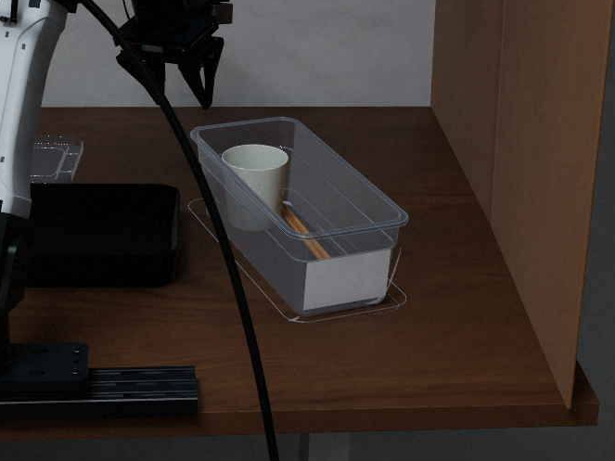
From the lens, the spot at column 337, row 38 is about 2.1 m away.
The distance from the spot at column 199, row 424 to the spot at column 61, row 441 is 1.0 m.
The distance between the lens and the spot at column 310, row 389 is 1.5 m.
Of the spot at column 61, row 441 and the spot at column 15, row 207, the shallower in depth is the spot at column 15, row 207.
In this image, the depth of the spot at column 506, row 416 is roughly 1.5 m.
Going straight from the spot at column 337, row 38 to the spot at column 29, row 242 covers 0.8 m.
